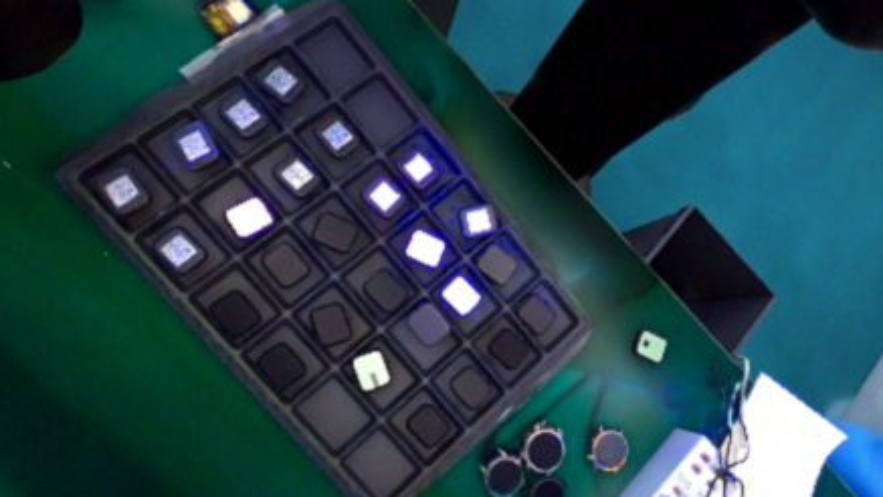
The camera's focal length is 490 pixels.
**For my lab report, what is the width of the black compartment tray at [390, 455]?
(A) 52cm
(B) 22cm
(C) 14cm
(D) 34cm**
(D) 34cm

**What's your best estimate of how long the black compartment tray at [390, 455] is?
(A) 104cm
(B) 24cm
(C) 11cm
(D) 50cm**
(D) 50cm

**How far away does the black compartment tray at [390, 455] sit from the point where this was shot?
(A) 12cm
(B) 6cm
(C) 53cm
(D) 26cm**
(C) 53cm

